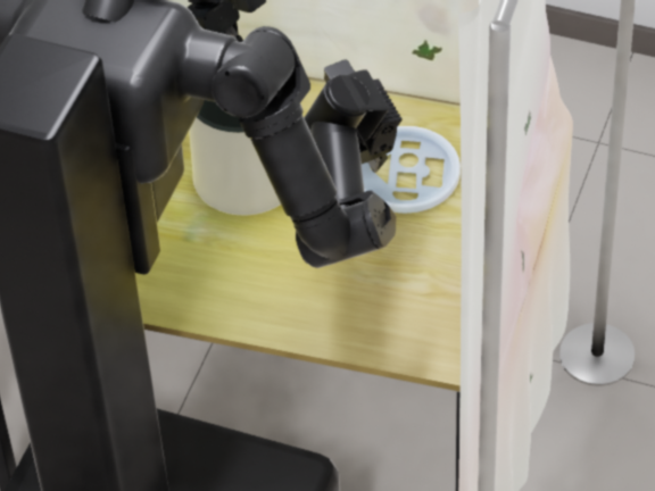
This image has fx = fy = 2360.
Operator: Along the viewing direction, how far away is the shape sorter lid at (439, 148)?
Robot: roughly 4.13 m
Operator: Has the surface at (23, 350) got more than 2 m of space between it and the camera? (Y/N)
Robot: Y
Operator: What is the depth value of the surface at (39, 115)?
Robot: roughly 3.22 m
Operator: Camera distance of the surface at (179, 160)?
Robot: roughly 3.66 m
